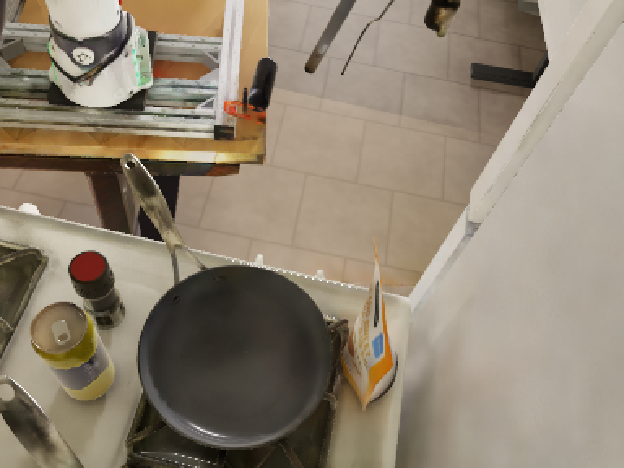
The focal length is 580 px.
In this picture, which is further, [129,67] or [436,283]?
[129,67]

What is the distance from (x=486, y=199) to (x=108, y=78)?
0.691m

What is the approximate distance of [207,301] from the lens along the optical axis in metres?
0.676

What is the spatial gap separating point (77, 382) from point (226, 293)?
19.0 cm

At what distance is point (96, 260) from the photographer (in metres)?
0.601

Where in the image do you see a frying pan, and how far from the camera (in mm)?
[264,338], 667 mm

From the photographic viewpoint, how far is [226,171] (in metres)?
1.127

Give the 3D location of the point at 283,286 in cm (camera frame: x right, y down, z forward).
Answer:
(-3.3, 6.1, 67.0)

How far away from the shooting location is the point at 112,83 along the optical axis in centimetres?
100.7

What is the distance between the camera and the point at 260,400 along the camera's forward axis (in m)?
0.628

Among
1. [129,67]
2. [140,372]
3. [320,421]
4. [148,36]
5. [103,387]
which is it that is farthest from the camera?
[148,36]

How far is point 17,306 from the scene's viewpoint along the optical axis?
693 millimetres

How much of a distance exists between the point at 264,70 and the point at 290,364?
26.96 inches

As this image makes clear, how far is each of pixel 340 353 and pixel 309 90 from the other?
168.0 cm

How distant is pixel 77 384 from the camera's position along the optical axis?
1.922ft

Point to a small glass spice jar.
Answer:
[112,314]

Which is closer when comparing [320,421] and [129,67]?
[320,421]

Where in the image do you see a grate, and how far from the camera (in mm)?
(324, 457), 638 mm

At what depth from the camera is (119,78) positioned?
1010mm

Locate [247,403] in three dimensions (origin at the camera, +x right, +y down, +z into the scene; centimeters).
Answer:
(-7.0, 18.4, 62.5)
